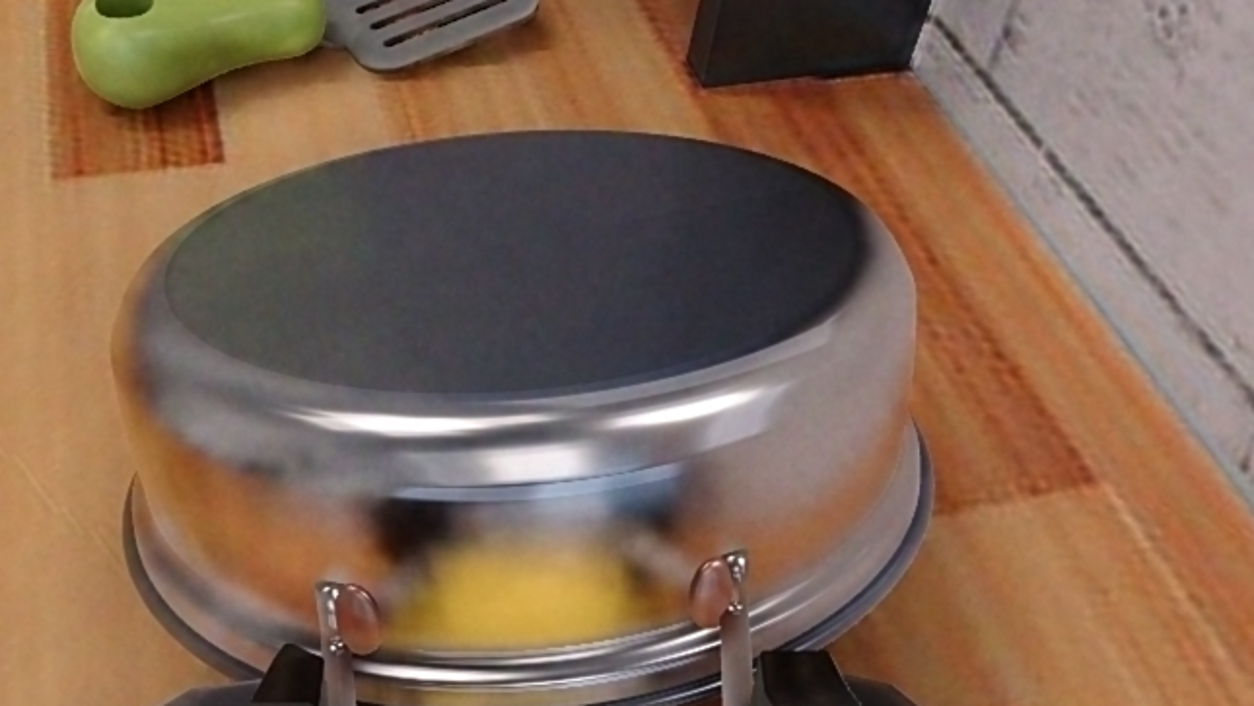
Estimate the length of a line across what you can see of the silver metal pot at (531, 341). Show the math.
Real size ≈ 9.2 cm
Edges: (122, 539), (931, 461)
Size in pixels = √((931 - 122)² + (539 - 461)²) = 813 px
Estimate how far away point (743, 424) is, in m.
0.117
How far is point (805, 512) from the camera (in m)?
0.124
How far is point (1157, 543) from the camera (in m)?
0.190
